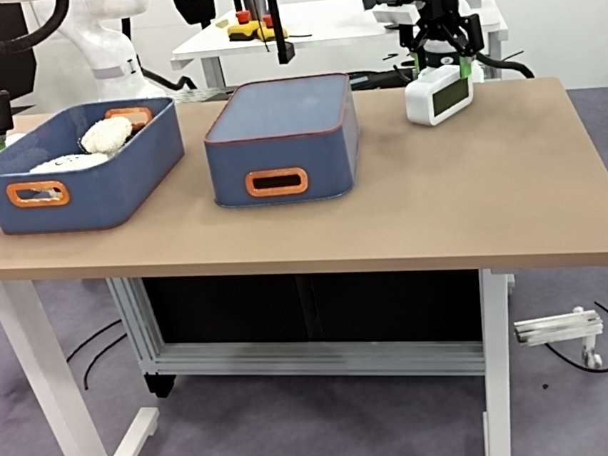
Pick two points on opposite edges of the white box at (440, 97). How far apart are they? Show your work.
Physical size ≈ 7.9 cm
Edge pixels: (428, 74), (450, 115)
Size in the image = sqrt((450 - 428)^2 + (115 - 74)^2) = 47 px
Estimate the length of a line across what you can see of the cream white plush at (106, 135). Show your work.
Physical size ≈ 8.3 cm
Edge pixels: (85, 149), (129, 121)
Size in the image = sqrt((129 - 85)^2 + (149 - 121)^2) = 52 px
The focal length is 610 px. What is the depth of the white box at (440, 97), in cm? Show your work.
Depth = focal length * physical size / size in the image = 610 * 7.9 / 47 = 102.5 cm
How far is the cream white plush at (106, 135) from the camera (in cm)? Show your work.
Depth = focal length * physical size / size in the image = 610 * 8.3 / 52 = 97.4 cm
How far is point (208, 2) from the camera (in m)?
2.537
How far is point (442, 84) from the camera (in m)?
0.999
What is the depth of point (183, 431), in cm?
163.8
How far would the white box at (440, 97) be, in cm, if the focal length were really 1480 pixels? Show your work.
Depth = focal length * physical size / size in the image = 1480 * 7.9 / 47 = 248.8 cm
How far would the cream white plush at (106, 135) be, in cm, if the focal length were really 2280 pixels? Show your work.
Depth = focal length * physical size / size in the image = 2280 * 8.3 / 52 = 363.9 cm
